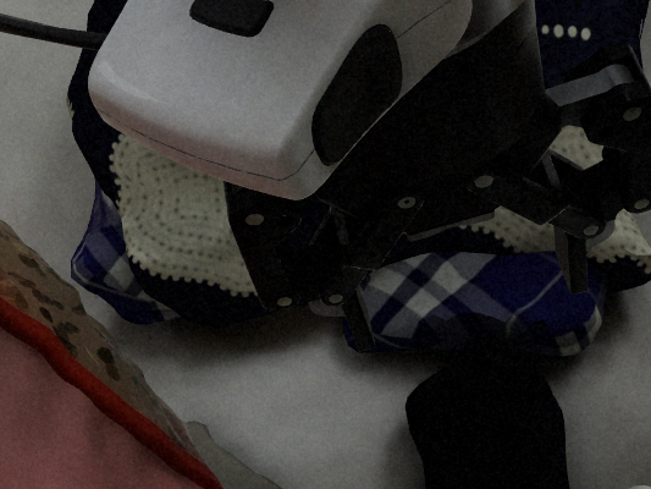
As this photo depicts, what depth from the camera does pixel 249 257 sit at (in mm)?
358

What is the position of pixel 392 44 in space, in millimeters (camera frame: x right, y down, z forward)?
(15, -45, 239)

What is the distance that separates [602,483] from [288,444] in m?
0.144

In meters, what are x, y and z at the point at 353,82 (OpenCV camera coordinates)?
(0.006, -0.036, 0.237)

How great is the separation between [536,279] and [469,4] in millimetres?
253

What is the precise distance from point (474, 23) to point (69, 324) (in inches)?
6.15

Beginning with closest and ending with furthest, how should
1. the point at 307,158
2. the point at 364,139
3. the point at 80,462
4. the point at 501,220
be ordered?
1. the point at 307,158
2. the point at 80,462
3. the point at 364,139
4. the point at 501,220

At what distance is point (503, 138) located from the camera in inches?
12.04

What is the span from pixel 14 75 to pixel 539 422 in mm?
378

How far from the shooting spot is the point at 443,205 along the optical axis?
357 millimetres

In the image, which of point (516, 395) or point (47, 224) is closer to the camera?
point (516, 395)

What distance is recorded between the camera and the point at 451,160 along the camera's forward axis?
302 mm

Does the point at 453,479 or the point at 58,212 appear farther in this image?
the point at 58,212

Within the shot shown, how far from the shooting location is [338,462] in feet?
1.615

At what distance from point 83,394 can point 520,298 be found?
0.242 metres

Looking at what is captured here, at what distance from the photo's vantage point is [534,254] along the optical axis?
48.6 cm

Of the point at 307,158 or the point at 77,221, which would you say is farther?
the point at 77,221

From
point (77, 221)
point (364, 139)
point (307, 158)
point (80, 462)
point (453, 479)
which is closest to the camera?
point (307, 158)

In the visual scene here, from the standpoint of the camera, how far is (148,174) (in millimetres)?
497

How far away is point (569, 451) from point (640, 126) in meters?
0.191

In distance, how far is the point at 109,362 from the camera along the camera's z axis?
33.2cm

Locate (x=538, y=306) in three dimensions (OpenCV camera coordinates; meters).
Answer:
(0.096, 0.028, 0.479)

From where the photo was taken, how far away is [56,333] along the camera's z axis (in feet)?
1.026
